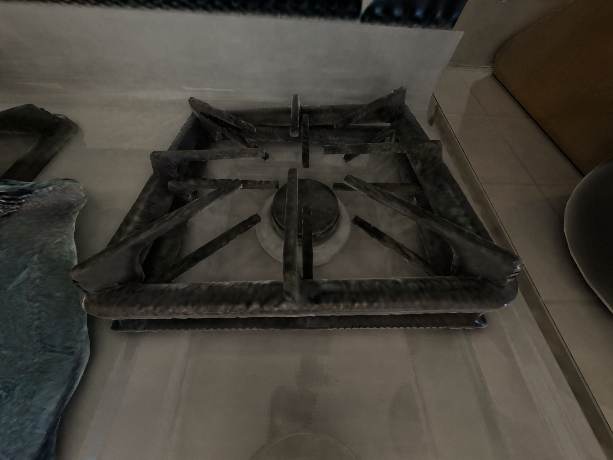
Could you figure out which of the burner grate at (x=117, y=285) and point (x=461, y=67) is farther away?
(1) point (x=461, y=67) (2) the burner grate at (x=117, y=285)
Answer:
1
what is distance of point (x=331, y=237) to the camera
(1) 0.09 metres (2) 0.04 metres (3) 0.19 metres
Answer:
3
Say the depth of point (x=94, y=443).
(1) 0.19 metres (2) 0.11 metres
Answer:
2
Can you tell how far point (x=31, y=2) is from the camera?
(1) 0.52 metres (2) 0.18 metres (3) 0.31 metres (4) 0.11 metres
Answer:
2
Point (x=548, y=178) — depth?
(1) 0.13 metres (2) 0.19 metres (3) 0.08 metres (4) 0.05 metres
Answer:
2
what depth is point (x=17, y=317) at
(1) 0.06 metres (2) 0.03 metres (3) 0.10 metres (4) 0.02 metres
Answer:
3
How far back from the lens is point (x=44, y=429)?
(1) 0.09 metres (2) 0.05 metres
Answer:
1
